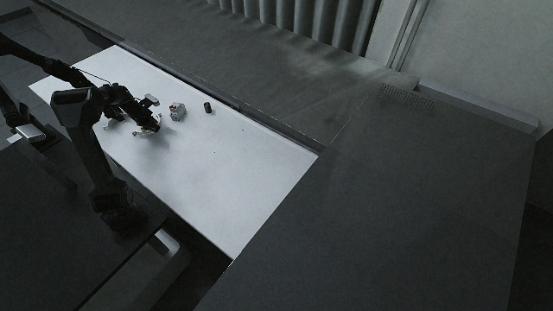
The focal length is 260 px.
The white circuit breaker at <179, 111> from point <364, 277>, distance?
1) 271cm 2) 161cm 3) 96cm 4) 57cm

3

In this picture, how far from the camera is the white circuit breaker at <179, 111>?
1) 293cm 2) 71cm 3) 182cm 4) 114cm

4

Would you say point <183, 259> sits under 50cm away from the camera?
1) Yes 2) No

2

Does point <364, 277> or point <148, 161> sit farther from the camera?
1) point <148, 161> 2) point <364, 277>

1

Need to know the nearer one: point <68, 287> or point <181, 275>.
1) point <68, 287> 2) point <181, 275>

1

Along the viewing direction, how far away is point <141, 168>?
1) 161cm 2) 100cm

2

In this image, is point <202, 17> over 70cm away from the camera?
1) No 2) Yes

2

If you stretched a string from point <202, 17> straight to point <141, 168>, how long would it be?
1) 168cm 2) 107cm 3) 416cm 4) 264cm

2

